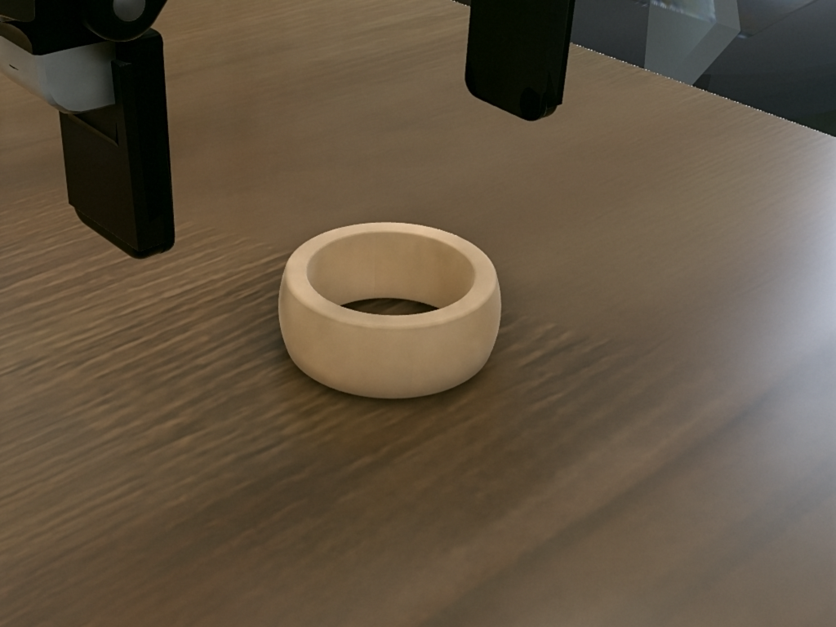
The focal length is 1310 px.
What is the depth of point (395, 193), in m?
0.314
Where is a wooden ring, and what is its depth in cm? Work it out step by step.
Position in the image: (462, 285)
Edges: (278, 310), (500, 310)
Span in pixels = 500 - 278 = 222 px
Physical span ≈ 4.1 cm
Distance from the camera = focal length · physical span / span in pixels = 1310 · 4.1 / 222 = 24.2 cm
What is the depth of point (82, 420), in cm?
23.3
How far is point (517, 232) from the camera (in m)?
0.299
